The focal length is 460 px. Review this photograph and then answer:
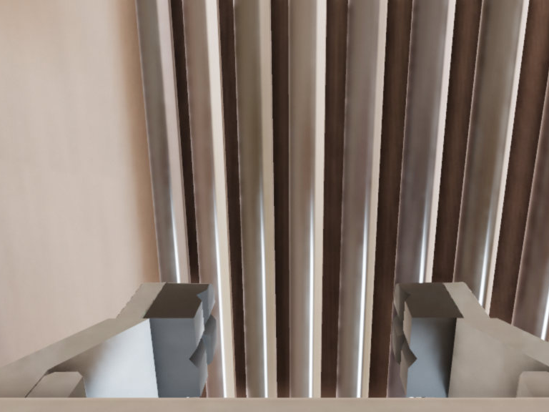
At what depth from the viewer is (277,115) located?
0.134 m

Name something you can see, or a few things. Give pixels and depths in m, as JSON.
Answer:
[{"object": "thin rod", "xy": [214, 177], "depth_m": 0.138}]

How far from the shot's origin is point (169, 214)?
0.149m

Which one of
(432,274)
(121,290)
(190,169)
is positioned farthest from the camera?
(121,290)

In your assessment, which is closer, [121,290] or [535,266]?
[535,266]

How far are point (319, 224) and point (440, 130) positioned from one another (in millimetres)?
42

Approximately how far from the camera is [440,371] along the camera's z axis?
8.7 centimetres

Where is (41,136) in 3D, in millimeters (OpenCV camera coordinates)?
(-83, -25, 174)

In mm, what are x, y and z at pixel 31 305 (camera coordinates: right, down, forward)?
(-103, 42, 205)

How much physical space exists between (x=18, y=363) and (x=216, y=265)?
76mm

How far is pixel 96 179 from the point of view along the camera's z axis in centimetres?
16.9

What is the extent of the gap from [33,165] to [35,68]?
0.118 feet

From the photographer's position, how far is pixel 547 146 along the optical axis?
3.92 inches

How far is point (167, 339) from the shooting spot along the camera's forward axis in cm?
8.8

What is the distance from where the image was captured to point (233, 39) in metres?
0.133

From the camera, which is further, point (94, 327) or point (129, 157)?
point (129, 157)

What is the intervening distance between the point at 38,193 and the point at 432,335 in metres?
0.157

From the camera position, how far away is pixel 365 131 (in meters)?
0.115
